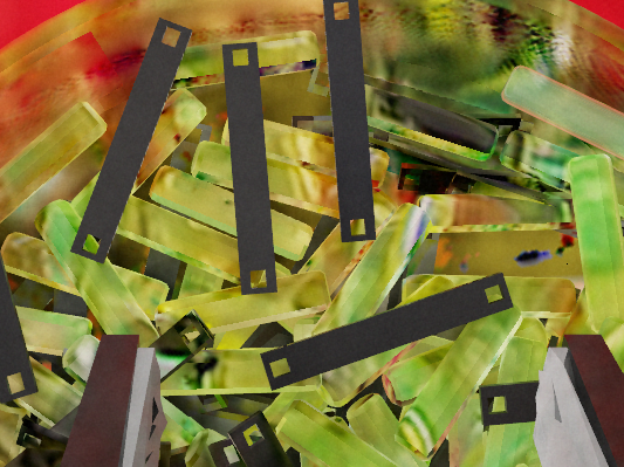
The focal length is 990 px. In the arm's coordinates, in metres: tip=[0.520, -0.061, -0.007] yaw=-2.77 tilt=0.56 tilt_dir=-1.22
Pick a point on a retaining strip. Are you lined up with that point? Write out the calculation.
Retaining strip: at (350, 138)
Spot straight below the gripper: (304, 302)
Offset right in the picture ~ 0.010 m
Offset up in the picture ~ 0.035 m
Picture right, in the arm's axes = (cos(yaw), sin(yaw)) = (cos(-2.77), sin(-2.77)) = (-0.932, -0.363)
Picture up, in the arm's axes = (-sin(yaw), cos(yaw)) = (0.363, -0.932)
Move = offset right * picture right + offset up * picture up = 0.010 * (-0.932, -0.363) + 0.035 * (0.363, -0.932) = (0.003, -0.036) m
Goal = tip + move = (0.520, -0.061) + (0.003, -0.036) = (0.523, -0.097) m
Distance to move = sqrt(0.003**2 + (-0.036)**2) = 0.036 m
Lined up (within 0.02 m)? 0.036 >= 0.02, so no
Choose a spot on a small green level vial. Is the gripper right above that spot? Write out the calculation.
Small green level vial: at (585, 114)
Spot straight below the gripper: (304, 302)
Offset right in the picture ~ 0.061 m
Offset up in the picture ~ 0.041 m
Picture right, in the arm's axes = (cos(yaw), sin(yaw)) = (cos(-2.77), sin(-2.77)) = (-0.932, -0.363)
Picture up, in the arm's axes = (-sin(yaw), cos(yaw)) = (0.363, -0.932)
Move = offset right * picture right + offset up * picture up = 0.061 * (-0.932, -0.363) + 0.041 * (0.363, -0.932) = (-0.042, -0.060) m
Goal = tip + move = (0.520, -0.061) + (-0.042, -0.060) = (0.478, -0.121) m
Distance to move = sqrt((-0.042)**2 + (-0.060)**2) = 0.073 m
Lined up (within 0.02 m)? 0.073 >= 0.02, so no
